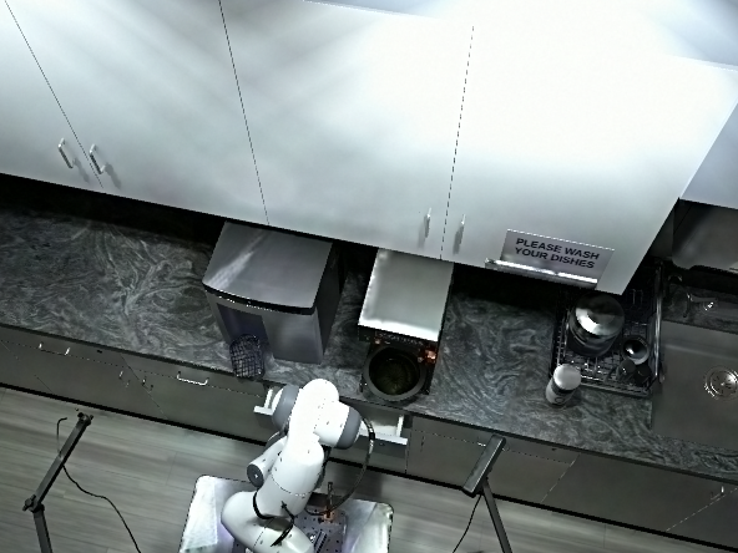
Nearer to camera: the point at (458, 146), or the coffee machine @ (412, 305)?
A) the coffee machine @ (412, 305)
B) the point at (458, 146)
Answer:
B)
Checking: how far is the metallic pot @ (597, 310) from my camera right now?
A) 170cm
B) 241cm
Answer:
B)
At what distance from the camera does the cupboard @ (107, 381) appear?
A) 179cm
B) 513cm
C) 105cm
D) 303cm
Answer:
D)
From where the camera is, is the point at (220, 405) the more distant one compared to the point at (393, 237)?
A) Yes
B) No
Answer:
A)
